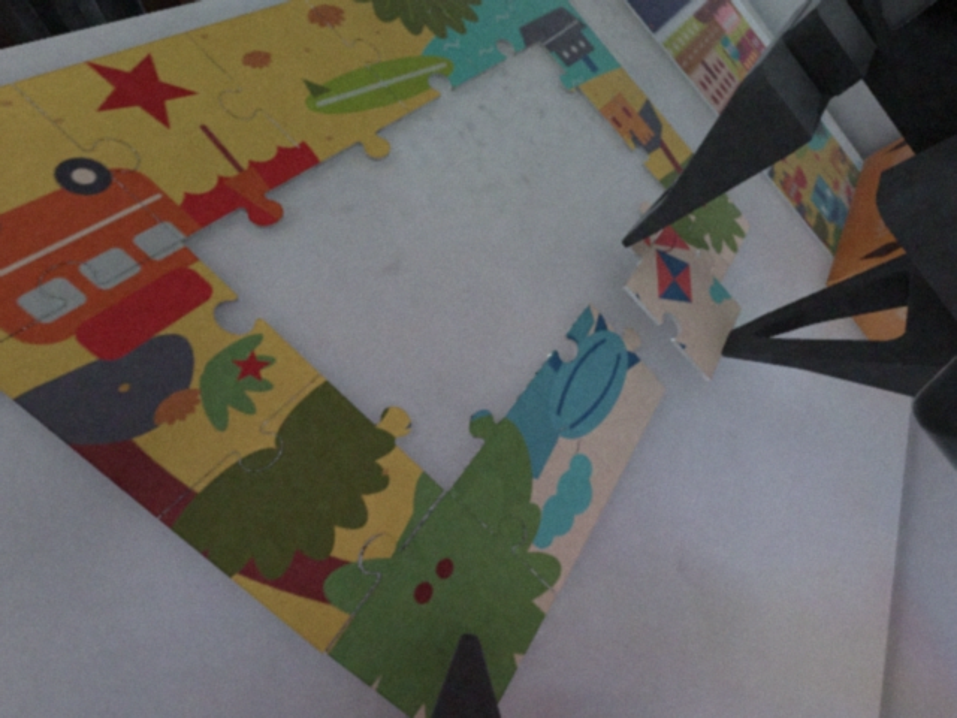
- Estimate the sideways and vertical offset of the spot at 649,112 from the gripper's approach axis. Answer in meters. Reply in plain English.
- Move the gripper 0.11 meters right and 0.21 meters up.
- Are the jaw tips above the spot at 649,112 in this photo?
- No.
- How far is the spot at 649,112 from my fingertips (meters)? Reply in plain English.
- About 0.29 meters from the spot at 649,112.
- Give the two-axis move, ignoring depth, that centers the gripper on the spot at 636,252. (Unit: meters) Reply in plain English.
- About 0.07 meters right and 0.12 meters up.
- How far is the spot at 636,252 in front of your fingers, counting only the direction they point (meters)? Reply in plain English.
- 0.08 meters along the approach axis.
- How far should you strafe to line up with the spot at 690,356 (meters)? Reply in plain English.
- Roughly 0.10 meters right.
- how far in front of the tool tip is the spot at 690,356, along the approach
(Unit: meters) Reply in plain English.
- I'd say 0.07 meters.
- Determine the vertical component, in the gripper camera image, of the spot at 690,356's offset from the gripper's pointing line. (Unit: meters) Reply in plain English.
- 0.07 meters up.
